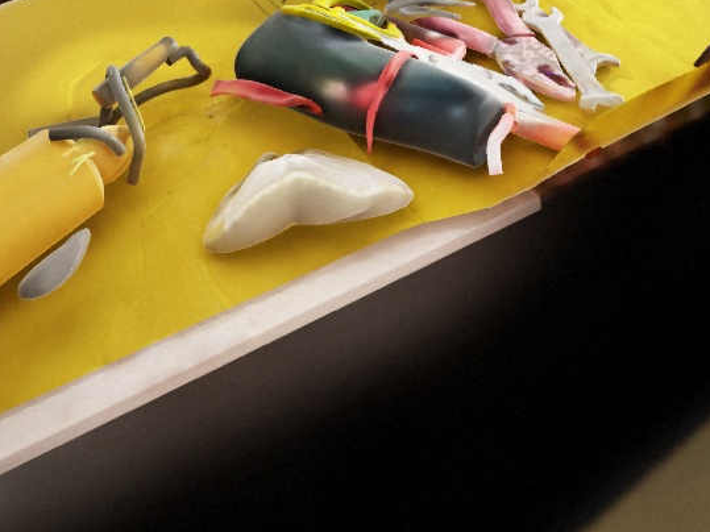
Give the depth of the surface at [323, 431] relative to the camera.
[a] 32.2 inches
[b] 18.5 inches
a
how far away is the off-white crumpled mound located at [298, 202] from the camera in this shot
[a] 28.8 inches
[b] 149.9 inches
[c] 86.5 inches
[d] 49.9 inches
a
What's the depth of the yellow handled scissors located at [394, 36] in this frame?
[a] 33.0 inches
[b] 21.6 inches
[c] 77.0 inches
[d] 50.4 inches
a
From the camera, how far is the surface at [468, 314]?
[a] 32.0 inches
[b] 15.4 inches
a
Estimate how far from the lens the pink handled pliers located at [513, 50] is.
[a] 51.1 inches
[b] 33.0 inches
b
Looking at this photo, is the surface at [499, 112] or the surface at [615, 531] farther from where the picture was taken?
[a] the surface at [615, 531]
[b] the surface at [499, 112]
a
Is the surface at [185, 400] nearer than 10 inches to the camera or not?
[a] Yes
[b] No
b
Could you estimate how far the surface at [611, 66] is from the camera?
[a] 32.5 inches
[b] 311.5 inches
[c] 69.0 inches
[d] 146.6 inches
a
